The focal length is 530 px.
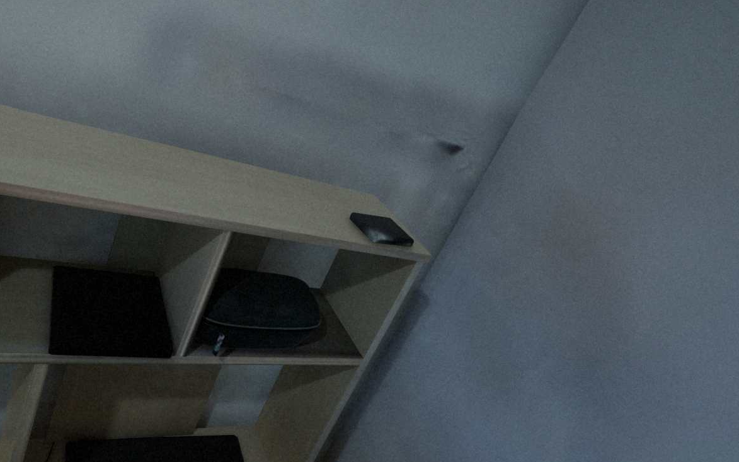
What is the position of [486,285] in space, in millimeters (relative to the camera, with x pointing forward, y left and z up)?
(1350, -297, -137)

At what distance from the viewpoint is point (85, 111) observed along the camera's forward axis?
2.915ft

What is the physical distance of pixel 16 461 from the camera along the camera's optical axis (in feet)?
2.81

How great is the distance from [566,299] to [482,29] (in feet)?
2.03

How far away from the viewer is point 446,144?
1.30 metres

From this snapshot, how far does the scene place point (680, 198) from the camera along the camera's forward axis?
101.8cm

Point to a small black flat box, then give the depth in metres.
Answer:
(376,227), 0.991 metres

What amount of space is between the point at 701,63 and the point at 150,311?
112.8 cm

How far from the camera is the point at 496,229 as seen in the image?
1352 mm

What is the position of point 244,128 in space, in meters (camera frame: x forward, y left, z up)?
(1.035, 0.245, 0.201)

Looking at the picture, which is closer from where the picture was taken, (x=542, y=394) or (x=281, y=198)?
(x=281, y=198)

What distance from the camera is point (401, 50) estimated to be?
110.3 centimetres

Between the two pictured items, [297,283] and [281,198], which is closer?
[281,198]

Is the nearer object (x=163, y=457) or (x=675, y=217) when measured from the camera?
(x=675, y=217)

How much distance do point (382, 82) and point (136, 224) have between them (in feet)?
1.88

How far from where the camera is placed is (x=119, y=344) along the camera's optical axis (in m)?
0.83

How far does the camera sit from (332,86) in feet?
3.52

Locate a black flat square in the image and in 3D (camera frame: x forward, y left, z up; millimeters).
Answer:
(85, 313), at (857, 463, -135)

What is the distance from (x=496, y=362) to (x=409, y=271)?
41.2 cm
